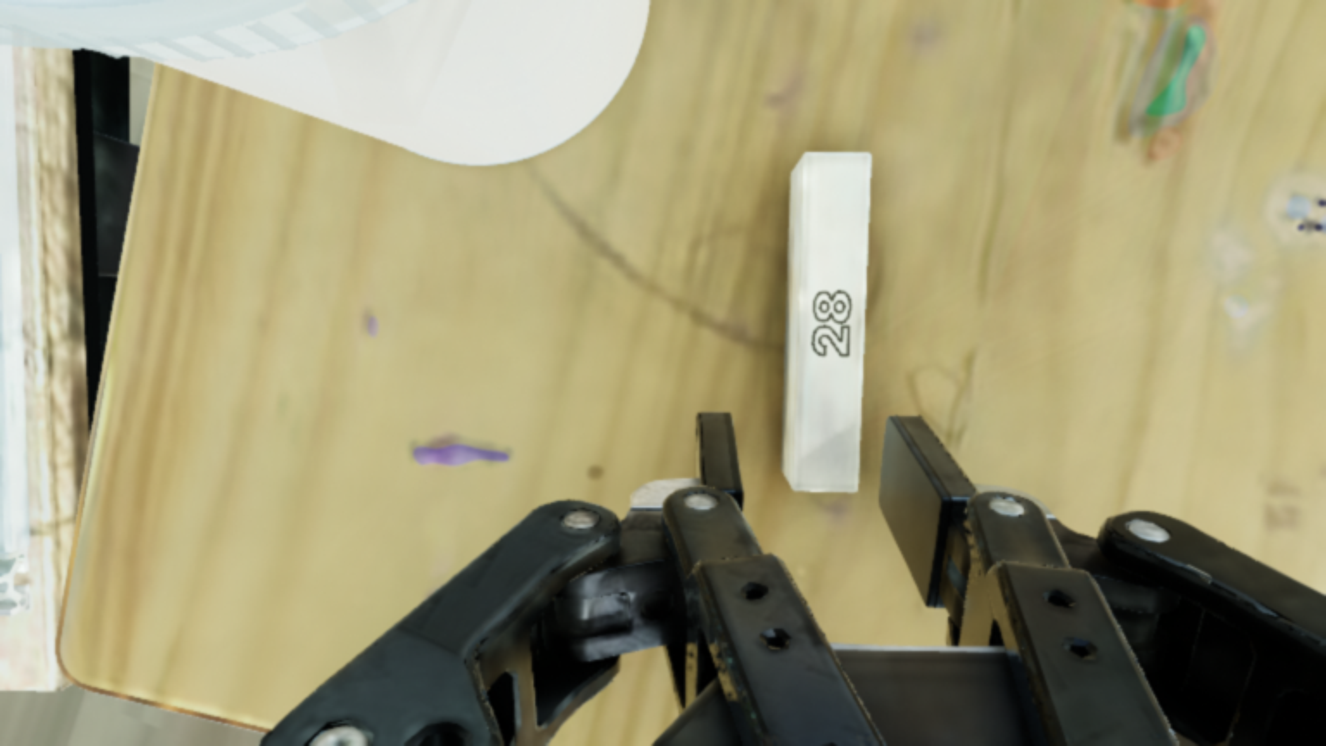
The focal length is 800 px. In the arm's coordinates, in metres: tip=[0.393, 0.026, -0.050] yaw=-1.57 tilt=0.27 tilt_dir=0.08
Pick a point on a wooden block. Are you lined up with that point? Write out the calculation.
Wooden block: at (822, 422)
Spot straight below the gripper: (798, 449)
Error right in the image ≈ 0.005 m
Error up in the image ≈ 0.006 m
Image right, in the arm's axes = (cos(yaw), sin(yaw)) = (cos(-1.57), sin(-1.57)) = (0.001, -1.000)
Image up, in the arm's axes = (-sin(yaw), cos(yaw)) = (1.000, 0.001)
Move = error right × image right + error up × image up = 0.005 × (0.001, -1.000) + 0.006 × (1.000, 0.001) = (0.006, -0.005) m
Target = tip + move = (0.393, 0.026) + (0.006, -0.005) = (0.399, 0.021) m
Distance to move = √(0.006² + (-0.005)²) = 0.008 m
Lined up (within 0.02 m)? 0.008 < 0.02, so yes
